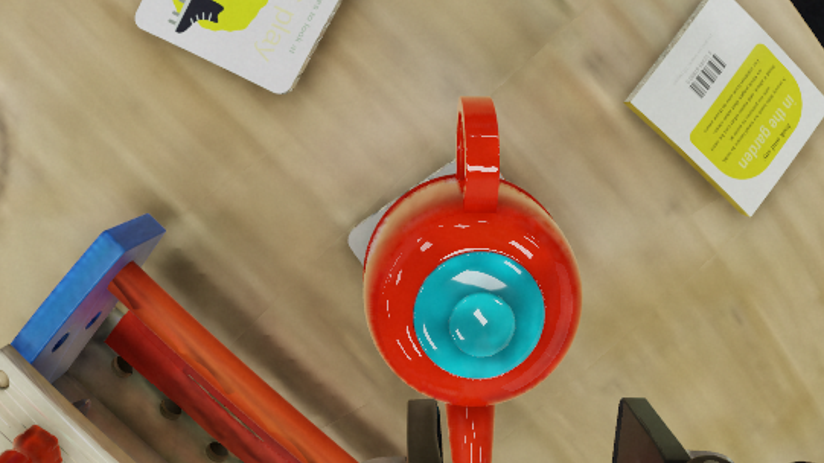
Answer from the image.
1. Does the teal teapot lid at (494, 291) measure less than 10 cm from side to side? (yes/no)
yes
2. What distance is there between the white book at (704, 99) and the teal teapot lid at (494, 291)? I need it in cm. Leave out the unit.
17.9
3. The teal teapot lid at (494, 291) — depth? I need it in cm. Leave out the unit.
27.6
